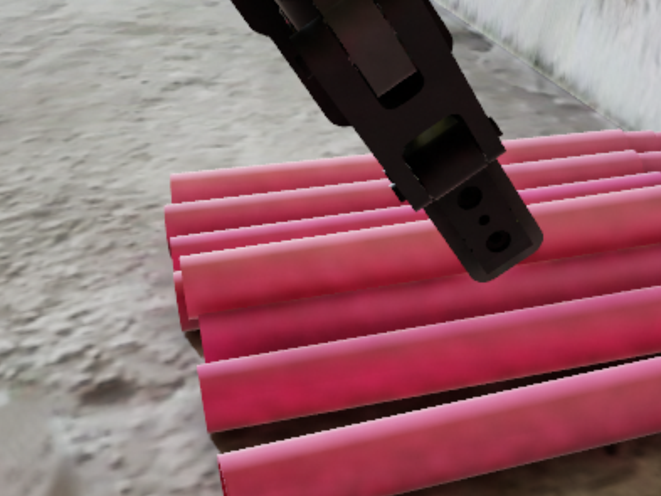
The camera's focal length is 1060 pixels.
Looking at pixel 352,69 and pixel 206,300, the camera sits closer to pixel 352,69.
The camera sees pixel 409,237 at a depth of 41.4 cm.
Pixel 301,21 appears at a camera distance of 22.7 cm.
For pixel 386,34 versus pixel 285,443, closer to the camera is pixel 386,34.
